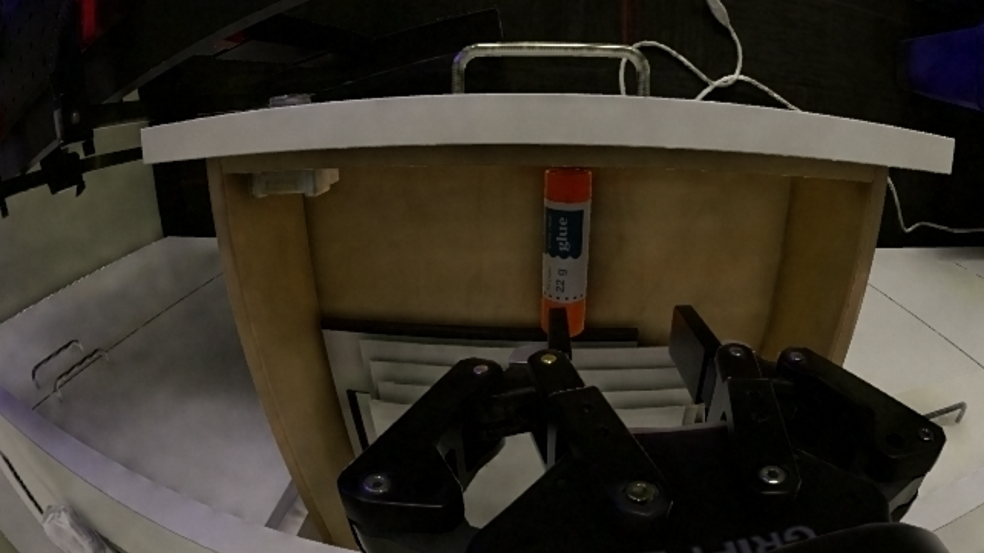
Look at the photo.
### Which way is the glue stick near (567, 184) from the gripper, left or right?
left

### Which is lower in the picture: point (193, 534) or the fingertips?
point (193, 534)

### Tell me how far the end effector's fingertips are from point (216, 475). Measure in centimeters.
around 38.8 centimeters

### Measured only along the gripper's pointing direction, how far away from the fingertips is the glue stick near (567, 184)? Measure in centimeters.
around 8.9 centimeters

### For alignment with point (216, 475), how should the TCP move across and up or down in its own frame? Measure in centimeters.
32.2 centimeters left / 20.7 centimeters down

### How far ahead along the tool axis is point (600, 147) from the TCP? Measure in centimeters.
around 3.3 centimeters

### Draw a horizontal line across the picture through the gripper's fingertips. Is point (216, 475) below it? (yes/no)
yes

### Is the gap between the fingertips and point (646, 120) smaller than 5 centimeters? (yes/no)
no

